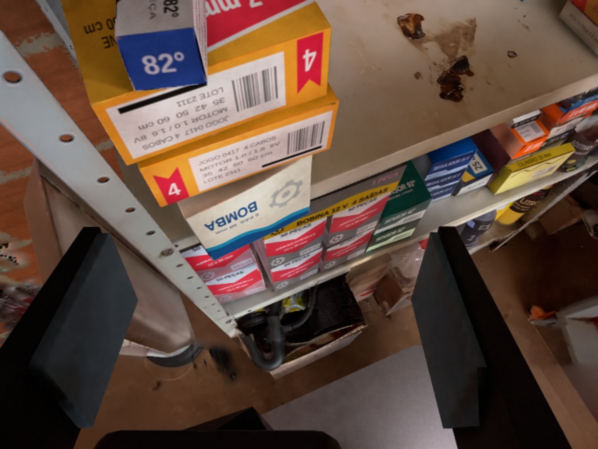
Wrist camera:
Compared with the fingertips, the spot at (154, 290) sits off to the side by 139 millimeters left.
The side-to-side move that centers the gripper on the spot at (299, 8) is 8 millimeters right.
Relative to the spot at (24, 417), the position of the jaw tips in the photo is higher.
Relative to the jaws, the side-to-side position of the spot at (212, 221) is 61 millimeters left.
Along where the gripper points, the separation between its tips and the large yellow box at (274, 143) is 176 millimeters.
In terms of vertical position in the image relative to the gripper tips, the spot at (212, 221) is further up.
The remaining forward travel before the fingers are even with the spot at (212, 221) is 166 millimeters.
